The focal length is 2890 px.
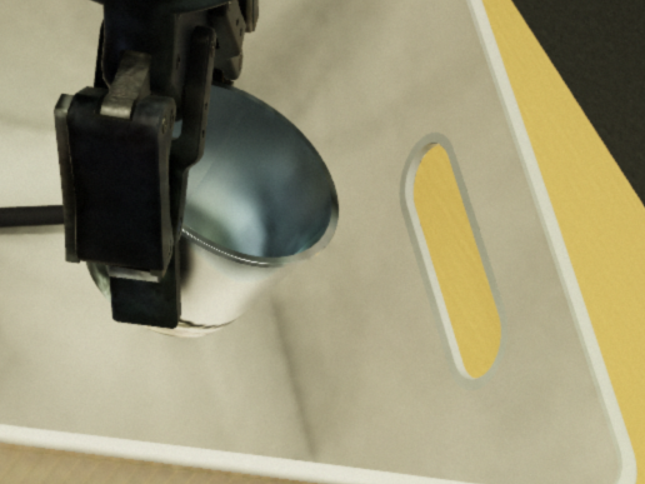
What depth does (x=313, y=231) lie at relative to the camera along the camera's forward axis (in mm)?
965

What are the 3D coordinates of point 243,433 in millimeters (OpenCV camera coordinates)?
(-30, 72, 1091)

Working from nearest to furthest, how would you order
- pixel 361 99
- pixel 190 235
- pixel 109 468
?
pixel 109 468 < pixel 190 235 < pixel 361 99

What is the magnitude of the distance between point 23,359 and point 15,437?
0.230 metres

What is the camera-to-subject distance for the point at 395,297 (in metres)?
1.075

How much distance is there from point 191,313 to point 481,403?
0.124m

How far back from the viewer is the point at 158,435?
1.062m

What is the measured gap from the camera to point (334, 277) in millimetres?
1112

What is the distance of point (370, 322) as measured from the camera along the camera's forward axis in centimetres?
108.5

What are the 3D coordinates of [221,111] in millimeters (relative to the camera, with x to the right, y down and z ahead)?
(-34, -44, 980)

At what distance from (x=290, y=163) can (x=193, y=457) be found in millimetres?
160

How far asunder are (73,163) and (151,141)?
28mm

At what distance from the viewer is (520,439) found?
0.994 m

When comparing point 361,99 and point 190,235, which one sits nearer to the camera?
point 190,235

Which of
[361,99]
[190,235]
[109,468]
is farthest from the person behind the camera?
[361,99]

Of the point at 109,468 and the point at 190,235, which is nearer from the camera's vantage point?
the point at 109,468

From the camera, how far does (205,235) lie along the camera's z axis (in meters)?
1.003

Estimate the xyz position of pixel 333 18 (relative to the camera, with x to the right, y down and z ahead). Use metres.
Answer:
(0.004, -0.088, 1.135)

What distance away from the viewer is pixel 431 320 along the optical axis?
1.052 m

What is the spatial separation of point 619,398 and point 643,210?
0.129 m

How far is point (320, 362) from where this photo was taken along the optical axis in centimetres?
111.0

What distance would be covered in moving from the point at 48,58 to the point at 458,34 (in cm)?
16.4
